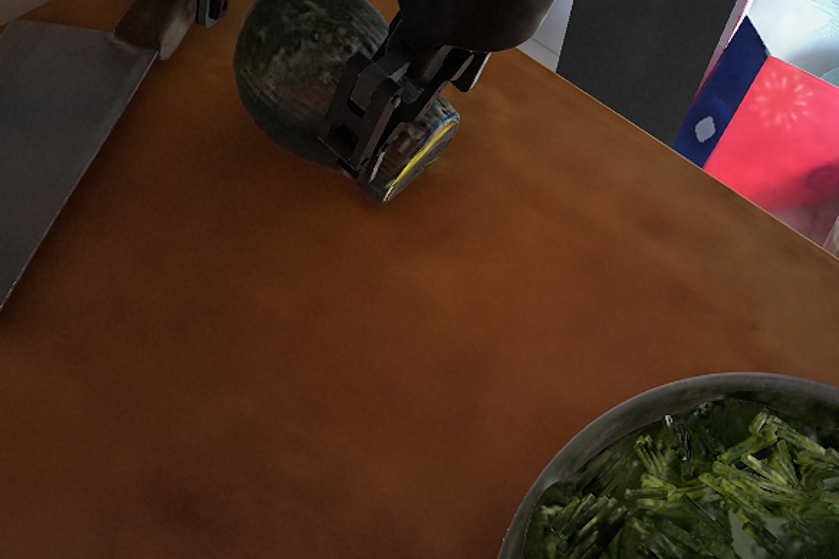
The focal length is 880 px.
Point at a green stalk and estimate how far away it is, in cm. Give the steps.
Pixel: (790, 492)
Endpoints: (712, 465), (808, 498)
Size in pixels = √((808 - 712)² + (498 - 465)²) = 102 px
Actual size ≈ 4.0 cm
Distance = focal length × actual size / size in pixels = 880 × 4.0 / 102 = 34.5 cm
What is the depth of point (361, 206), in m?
0.521
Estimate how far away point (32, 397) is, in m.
0.434
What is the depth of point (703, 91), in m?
1.534
